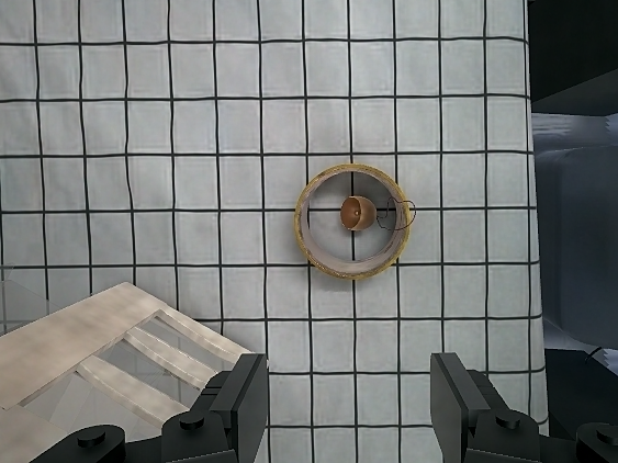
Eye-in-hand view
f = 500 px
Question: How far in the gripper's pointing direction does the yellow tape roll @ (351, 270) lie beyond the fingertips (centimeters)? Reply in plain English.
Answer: Counting only the direction the gripper points, the yellow tape roll @ (351, 270) is ahead of the jaw tips by 24.2 cm.

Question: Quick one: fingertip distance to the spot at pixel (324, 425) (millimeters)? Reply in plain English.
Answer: The spot at pixel (324, 425) is located 330 mm from the end effector's fingertips.

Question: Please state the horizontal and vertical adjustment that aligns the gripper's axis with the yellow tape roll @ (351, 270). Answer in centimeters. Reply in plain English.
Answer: The in-plane displacement from the gripper axis to the yellow tape roll @ (351, 270) amounts to 0.4 cm right and 1.7 cm down.

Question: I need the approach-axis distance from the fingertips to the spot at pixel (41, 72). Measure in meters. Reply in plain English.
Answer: The approach-axis offset between the TCP and the spot at pixel (41, 72) is 0.295 m.

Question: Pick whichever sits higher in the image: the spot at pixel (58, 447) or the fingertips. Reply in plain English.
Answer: The fingertips are higher in the image.

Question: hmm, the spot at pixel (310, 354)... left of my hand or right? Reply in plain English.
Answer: To reach the spot at pixel (310, 354), the hand has to go left.

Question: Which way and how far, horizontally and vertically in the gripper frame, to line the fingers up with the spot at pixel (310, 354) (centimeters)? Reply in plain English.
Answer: The sideways and vertical offset from the gripper's axis to the spot at pixel (310, 354) is 3.2 cm left and 10.2 cm down.

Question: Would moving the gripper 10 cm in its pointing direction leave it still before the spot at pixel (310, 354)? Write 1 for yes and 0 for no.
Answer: 1

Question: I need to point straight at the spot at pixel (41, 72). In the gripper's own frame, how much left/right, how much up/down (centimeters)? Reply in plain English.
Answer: Aligning the claw with the spot at pixel (41, 72) in the end effector's frame takes 26.3 cm left and 14.3 cm up.

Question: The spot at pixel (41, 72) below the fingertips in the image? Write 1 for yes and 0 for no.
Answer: 0.

